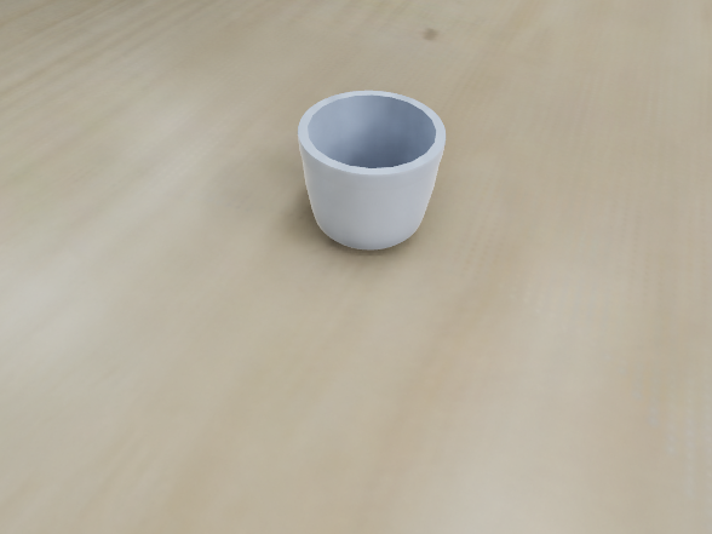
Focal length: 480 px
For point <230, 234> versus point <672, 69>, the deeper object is point <672, 69>.
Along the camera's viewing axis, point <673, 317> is 0.096 m out.
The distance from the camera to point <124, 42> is 0.170 m.
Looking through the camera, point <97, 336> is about 0.091 m away.
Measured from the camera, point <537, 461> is 0.076 m away.
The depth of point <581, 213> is 0.115 m.
